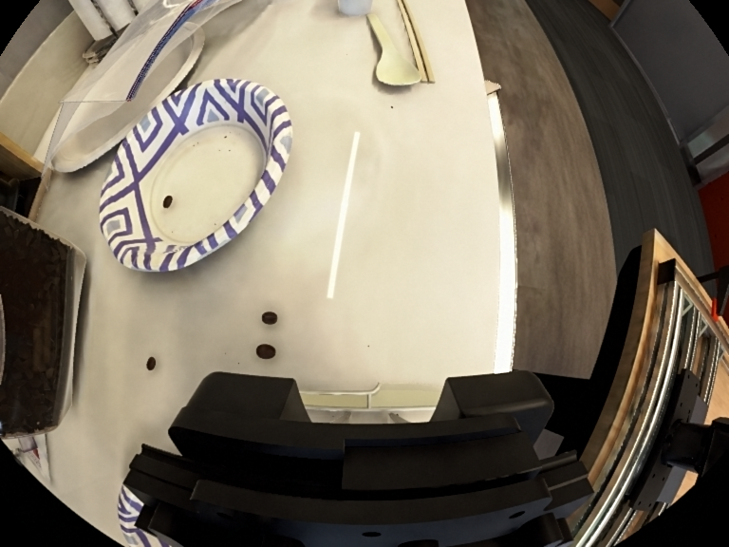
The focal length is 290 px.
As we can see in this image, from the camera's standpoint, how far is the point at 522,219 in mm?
1120

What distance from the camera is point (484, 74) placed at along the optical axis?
1321mm

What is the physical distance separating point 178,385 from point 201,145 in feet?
0.584

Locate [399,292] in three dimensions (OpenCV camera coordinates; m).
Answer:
(0.021, 0.012, 0.172)

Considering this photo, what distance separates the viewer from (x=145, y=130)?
6.39 inches

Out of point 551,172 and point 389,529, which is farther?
point 551,172

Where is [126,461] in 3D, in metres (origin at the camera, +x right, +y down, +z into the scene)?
(-0.183, 0.144, 0.138)

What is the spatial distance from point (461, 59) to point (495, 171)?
0.137m

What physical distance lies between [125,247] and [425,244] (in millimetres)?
189

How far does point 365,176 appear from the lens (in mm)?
188

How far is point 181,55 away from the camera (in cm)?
22.1

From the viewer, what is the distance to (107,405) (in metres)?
0.147

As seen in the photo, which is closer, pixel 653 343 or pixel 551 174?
pixel 653 343

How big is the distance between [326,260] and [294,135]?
100 mm

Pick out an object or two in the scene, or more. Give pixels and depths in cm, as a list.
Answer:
- nearly empty bowl (186, 158): 18.9 cm
- pale plastic spoon (401, 68): 20.9 cm
- clear zip bag (137, 47): 13.3 cm

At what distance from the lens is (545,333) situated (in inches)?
40.08

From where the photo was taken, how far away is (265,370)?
0.160 metres

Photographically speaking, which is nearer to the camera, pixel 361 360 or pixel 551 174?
pixel 361 360
